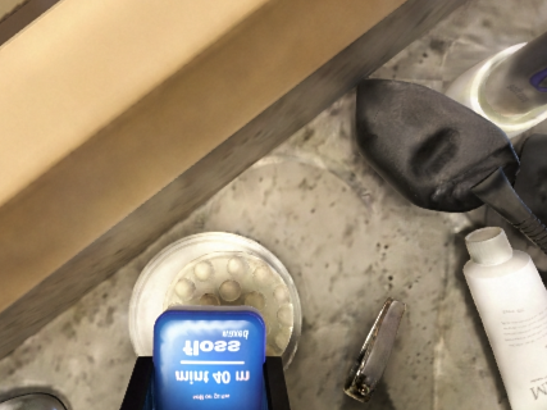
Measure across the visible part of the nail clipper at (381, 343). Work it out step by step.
Physical size ≈ 5.7 cm
Edges: (354, 398), (402, 302)
Size in the image = √((402 - 354)² + (398 - 302)²) = 107 px
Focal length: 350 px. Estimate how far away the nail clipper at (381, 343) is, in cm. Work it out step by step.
Depth = focal length · physical size / size in the image = 350 · 5.7 / 107 = 18.6 cm
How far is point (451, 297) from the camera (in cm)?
19.1
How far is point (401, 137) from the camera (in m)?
0.159
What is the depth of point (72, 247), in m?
0.102
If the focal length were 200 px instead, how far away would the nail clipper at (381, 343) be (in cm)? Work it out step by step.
Depth = focal length · physical size / size in the image = 200 · 5.7 / 107 = 10.7 cm
